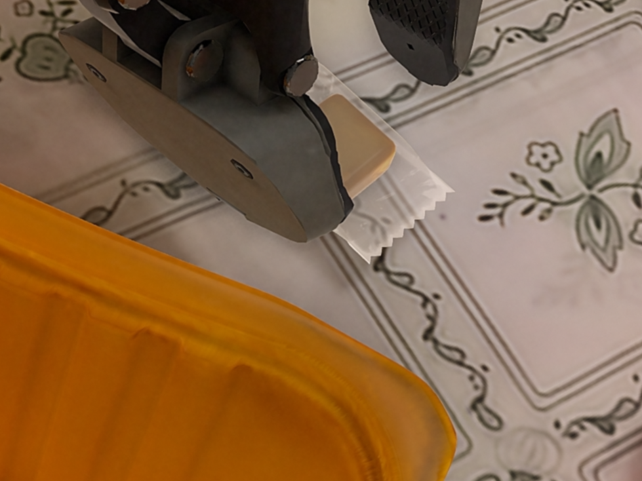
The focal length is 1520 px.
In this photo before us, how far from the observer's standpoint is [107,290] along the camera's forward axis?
23.9 centimetres

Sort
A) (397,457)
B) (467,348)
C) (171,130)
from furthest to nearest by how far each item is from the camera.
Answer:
(467,348) → (171,130) → (397,457)

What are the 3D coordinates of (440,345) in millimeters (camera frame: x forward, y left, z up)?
(317, -25, -22)

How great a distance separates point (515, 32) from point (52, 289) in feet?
0.521

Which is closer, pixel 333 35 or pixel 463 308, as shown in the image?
pixel 463 308

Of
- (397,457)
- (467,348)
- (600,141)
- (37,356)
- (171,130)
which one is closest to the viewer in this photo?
(397,457)

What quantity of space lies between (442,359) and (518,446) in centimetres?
2.4

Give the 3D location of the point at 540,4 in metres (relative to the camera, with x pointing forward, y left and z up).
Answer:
(0.365, -0.053, 0.057)

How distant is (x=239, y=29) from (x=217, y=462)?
74 mm

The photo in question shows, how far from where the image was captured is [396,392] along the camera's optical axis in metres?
0.236

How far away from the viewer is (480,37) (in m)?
0.357

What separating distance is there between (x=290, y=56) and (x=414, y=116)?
98mm

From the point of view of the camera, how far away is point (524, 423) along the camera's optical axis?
0.312 meters

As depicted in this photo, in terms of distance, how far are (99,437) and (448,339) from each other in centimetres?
8.7

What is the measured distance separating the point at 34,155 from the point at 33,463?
75 millimetres

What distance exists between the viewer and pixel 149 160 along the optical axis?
1.065 feet

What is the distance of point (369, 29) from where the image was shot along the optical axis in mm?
353

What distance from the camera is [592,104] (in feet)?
1.161

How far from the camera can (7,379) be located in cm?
25.6

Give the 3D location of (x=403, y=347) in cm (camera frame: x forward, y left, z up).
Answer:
(31.5, -1.7, -2.2)

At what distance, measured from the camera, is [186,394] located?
245 millimetres

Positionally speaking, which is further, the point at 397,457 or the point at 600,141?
the point at 600,141

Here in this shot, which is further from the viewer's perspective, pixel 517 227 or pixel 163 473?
pixel 517 227
